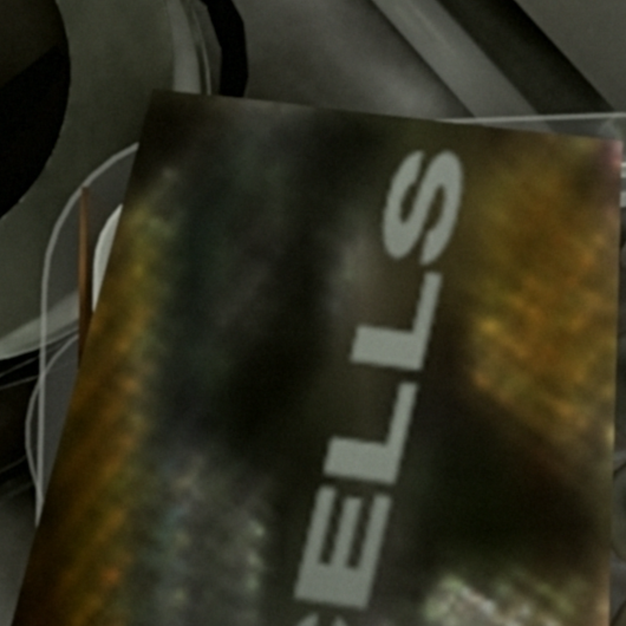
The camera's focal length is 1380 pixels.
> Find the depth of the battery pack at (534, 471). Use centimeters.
Roughly 11.5 cm.
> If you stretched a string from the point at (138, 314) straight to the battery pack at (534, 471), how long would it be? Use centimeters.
3.6 cm
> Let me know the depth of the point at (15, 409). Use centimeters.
Depth: 21.8 cm.
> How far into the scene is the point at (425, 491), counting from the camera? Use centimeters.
Approximately 11.6 cm.
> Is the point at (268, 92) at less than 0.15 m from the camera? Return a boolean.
False
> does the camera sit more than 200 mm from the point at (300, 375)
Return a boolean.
False
